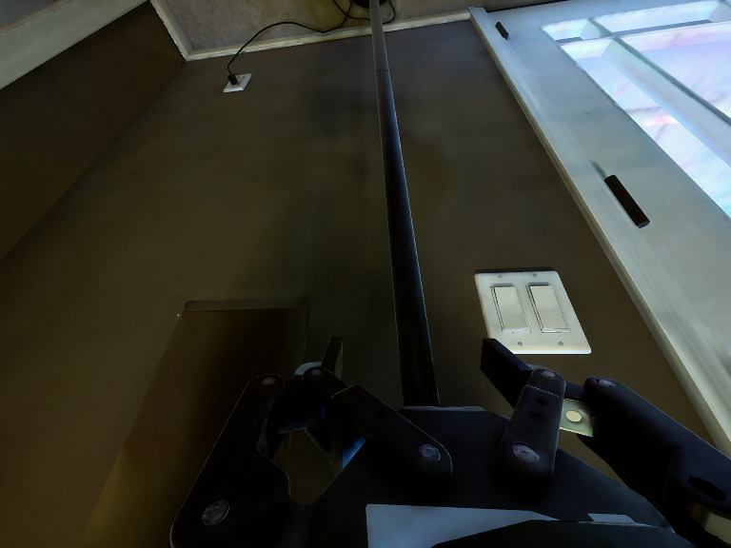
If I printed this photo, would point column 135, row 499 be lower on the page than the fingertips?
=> Yes.
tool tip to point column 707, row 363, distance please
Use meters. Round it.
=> 0.35 meters away.
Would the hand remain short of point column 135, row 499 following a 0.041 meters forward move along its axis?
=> Yes
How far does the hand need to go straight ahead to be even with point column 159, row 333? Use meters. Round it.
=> 0.20 meters more.
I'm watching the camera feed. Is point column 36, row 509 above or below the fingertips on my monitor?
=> In the shot, point column 36, row 509 is below the fingertips.
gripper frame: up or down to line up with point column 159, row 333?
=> It's down.
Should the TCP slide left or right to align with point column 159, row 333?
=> I'd say left.
